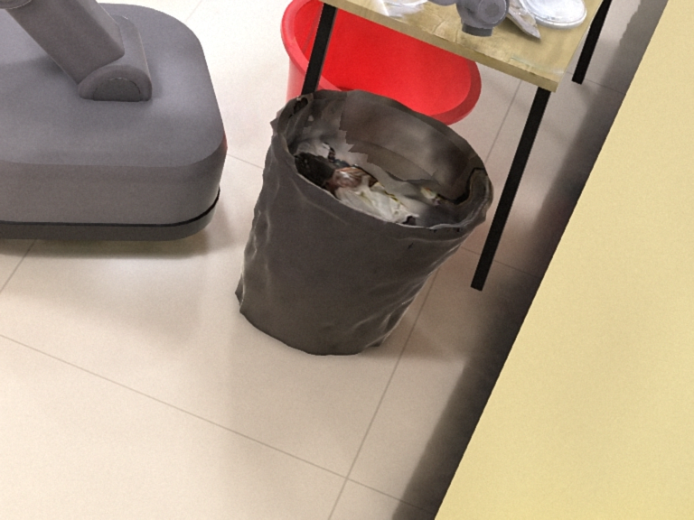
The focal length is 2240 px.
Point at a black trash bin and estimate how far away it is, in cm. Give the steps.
Pixel: (349, 263)
Edges: (342, 355), (394, 99)
Span in pixels = sqrt((394 - 342)**2 + (355 - 99)**2) = 261 px
Physical span ~ 53.7 cm
Distance = focal length * physical span / span in pixels = 2240 * 53.7 / 261 = 460.9 cm
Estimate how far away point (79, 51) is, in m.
4.562
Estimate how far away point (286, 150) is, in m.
4.369
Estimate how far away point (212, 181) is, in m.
4.668
